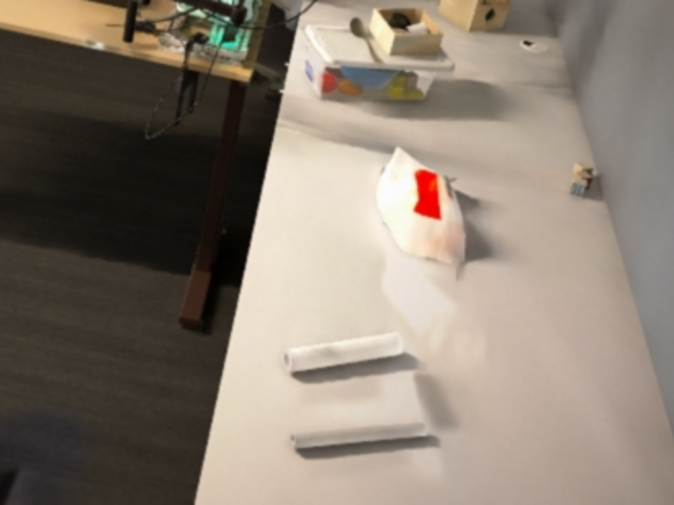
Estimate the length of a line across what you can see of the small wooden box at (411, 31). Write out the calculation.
Physical span ≈ 17.7 cm
Opposite edges: (369, 31), (441, 31)
Span in the image = 441 - 369 = 72 px
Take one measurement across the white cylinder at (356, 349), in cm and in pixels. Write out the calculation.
Physical span ≈ 21.3 cm
Opposite edges: (283, 362), (402, 342)
Span in the image = sqrt((402 - 283)^2 + (362 - 342)^2) = 121 px
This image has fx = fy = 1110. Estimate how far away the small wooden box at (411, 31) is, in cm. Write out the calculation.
Depth = focal length * physical span / span in the image = 1110 * 17.7 / 72 = 272.9 cm
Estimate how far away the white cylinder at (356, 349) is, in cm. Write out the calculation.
Depth = focal length * physical span / span in the image = 1110 * 21.3 / 121 = 195.4 cm
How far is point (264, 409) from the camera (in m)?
1.757
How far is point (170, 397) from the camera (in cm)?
327.1
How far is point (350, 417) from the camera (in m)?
1.774
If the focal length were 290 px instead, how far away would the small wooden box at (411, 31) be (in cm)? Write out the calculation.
Depth = focal length * physical span / span in the image = 290 * 17.7 / 72 = 71.3 cm
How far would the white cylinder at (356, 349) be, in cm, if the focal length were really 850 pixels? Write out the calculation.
Depth = focal length * physical span / span in the image = 850 * 21.3 / 121 = 149.6 cm
